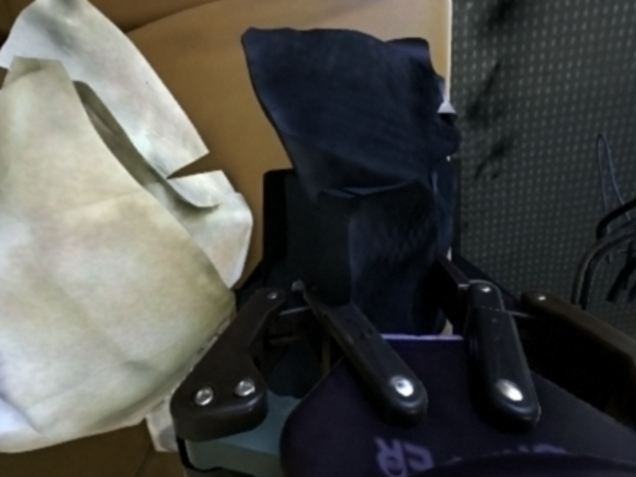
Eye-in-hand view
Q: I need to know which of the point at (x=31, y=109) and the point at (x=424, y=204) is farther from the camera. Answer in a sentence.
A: Depth comparison of the point at (x=31, y=109) and the point at (x=424, y=204): the farther is the point at (x=31, y=109).
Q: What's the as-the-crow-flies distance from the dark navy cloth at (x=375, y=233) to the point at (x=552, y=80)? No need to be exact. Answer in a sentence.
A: The dark navy cloth at (x=375, y=233) and the point at (x=552, y=80) sit about 38 in from each other.
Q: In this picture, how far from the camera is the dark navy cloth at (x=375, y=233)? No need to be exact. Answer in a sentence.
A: In camera coordinates, the dark navy cloth at (x=375, y=233) has a depth of 4 in.
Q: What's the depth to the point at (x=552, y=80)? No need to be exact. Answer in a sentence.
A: From the viewpoint of this photo, the point at (x=552, y=80) is 30 in away.
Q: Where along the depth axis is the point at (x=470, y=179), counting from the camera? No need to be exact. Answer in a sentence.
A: The scene depth at the point at (x=470, y=179) is 33 in.
